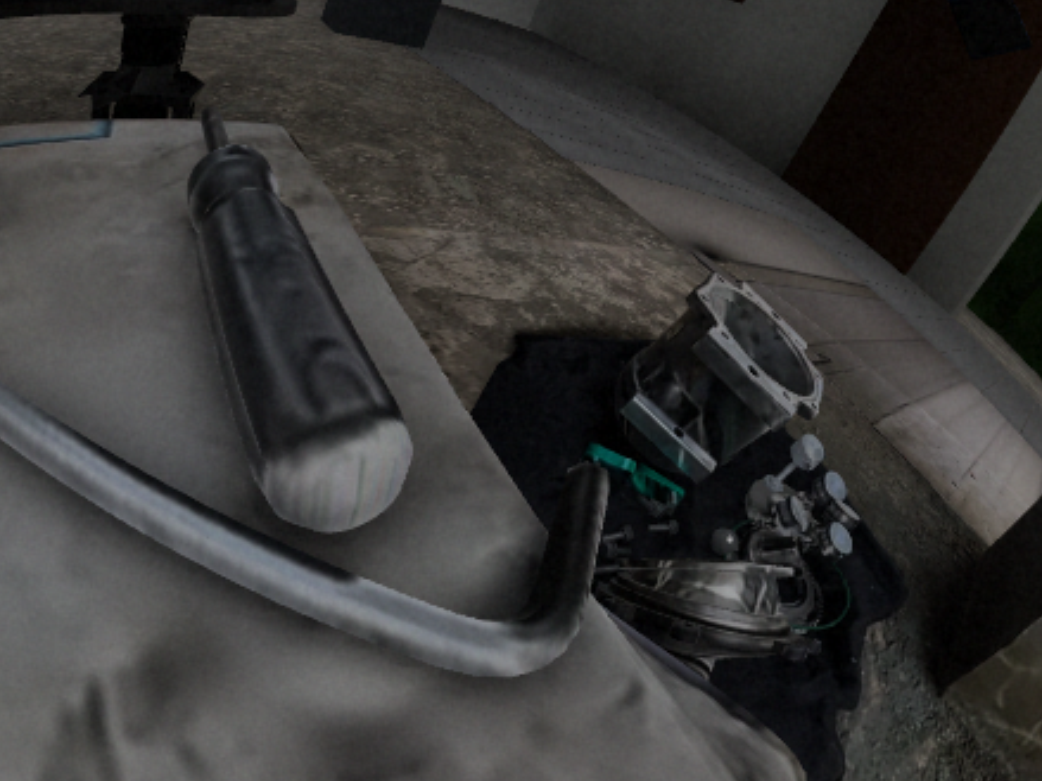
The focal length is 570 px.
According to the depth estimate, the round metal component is 45.5 cm from the camera.
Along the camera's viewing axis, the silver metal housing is 46.5 cm out.
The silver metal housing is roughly 12.3 cm across.
